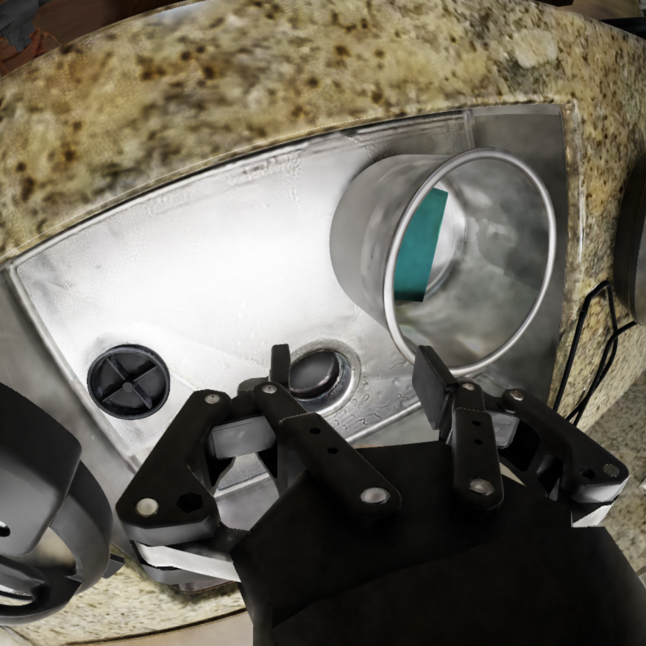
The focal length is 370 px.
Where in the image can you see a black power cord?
(592, 389)

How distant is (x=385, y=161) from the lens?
0.318 m

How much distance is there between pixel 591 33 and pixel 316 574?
0.434 metres

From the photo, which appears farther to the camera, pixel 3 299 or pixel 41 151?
pixel 3 299

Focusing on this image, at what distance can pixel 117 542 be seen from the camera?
0.888 feet

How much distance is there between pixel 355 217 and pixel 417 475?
249mm

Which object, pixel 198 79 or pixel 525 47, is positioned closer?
pixel 198 79

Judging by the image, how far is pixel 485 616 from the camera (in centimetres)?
3.0

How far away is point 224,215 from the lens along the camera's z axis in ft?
1.034

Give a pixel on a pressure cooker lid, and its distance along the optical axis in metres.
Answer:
(43, 519), 0.140 metres

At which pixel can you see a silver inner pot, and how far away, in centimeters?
(508,268), 35.6 centimeters

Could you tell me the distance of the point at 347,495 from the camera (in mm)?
71

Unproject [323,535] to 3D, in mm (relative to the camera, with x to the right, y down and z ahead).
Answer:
(0, 45, 68)

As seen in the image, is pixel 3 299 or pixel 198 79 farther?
pixel 3 299

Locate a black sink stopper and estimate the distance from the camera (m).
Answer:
(129,376), 0.324 m

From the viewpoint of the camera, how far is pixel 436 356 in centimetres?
14.9

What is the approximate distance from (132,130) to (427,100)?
0.164 m

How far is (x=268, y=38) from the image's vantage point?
14.1cm

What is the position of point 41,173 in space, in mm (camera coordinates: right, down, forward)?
(-134, -71, 128)

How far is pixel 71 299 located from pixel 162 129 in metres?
0.228

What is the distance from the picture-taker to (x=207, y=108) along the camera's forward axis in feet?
0.483
